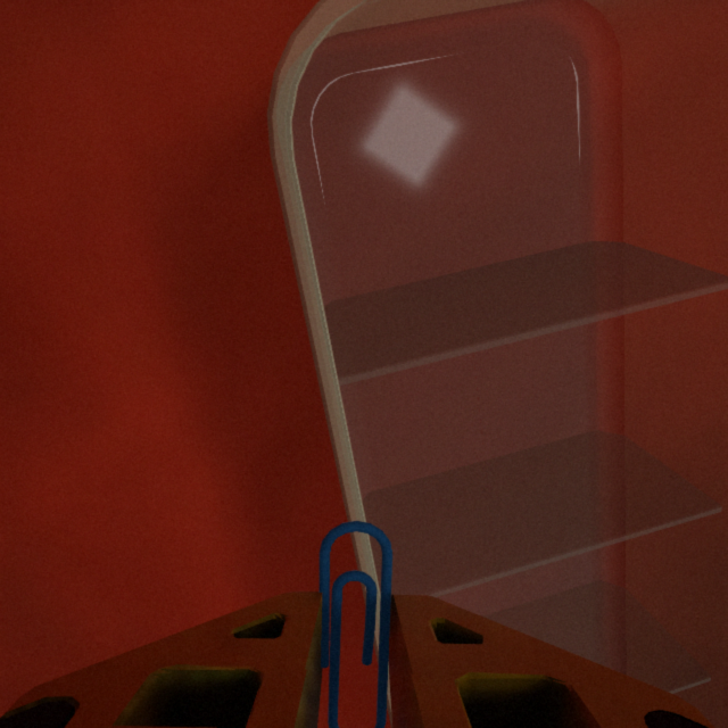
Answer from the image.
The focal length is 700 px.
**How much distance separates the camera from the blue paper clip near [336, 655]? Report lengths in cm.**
9.1 cm.

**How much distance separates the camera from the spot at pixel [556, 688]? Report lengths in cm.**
6.8 cm.

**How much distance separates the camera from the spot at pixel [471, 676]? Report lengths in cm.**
6.9 cm.

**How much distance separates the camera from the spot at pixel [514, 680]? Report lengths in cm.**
6.9 cm.

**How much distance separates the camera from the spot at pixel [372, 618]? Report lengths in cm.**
8.9 cm.

